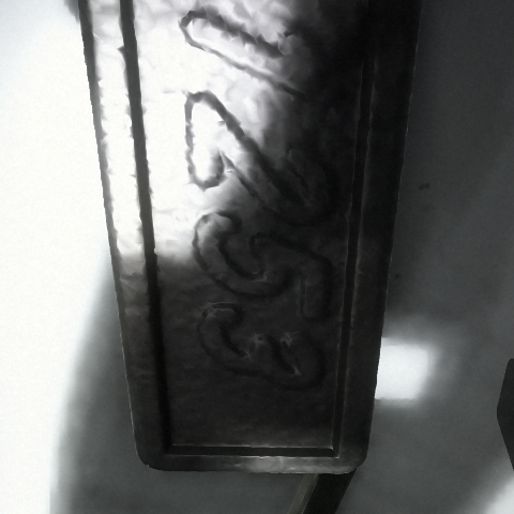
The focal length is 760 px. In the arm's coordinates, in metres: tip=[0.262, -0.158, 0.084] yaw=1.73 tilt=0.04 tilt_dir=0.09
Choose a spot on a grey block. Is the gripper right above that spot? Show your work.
Grey block: pixel (286, 148)
Spot straight below the gripper: (252, 262)
Error right in the picture ≈ 0.006 m
Error up in the picture ≈ 0.022 m
Picture right, in the arm's axes = (cos(yaw), sin(yaw)) = (cos(1.73), sin(1.73)) = (-0.159, 0.987)
Picture up, in the arm's axes = (-sin(yaw), cos(yaw)) = (-0.987, -0.159)
Move = error right × picture right + error up × picture up = 0.006 × (-0.159, 0.987) + 0.022 × (-0.987, -0.159) = (-0.023, 0.002) m
New position = tip + move = (0.262, -0.158) + (-0.023, 0.002) = (0.239, -0.156) m
Distance to move = √((-0.023)² + 0.002²) = 0.023 m
Lined up (within 0.02 m)? 0.023 ≥ 0.02, so no
